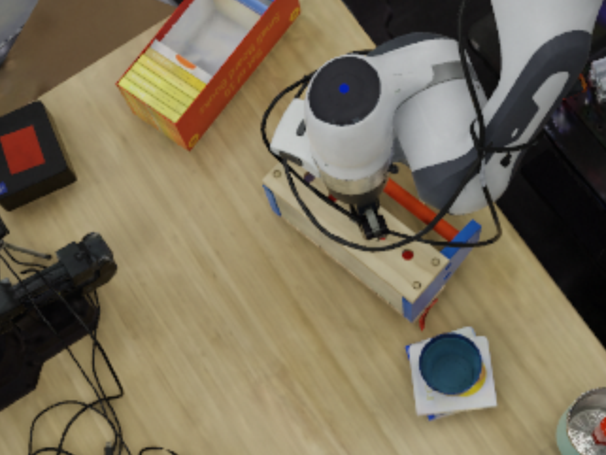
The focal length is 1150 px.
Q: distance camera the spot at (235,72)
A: about 1.58 meters
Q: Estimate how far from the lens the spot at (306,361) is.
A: about 1.50 meters
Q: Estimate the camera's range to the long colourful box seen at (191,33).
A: about 1.65 meters
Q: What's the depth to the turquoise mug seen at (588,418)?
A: about 1.42 meters
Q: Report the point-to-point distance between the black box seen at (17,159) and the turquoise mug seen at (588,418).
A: about 0.83 meters
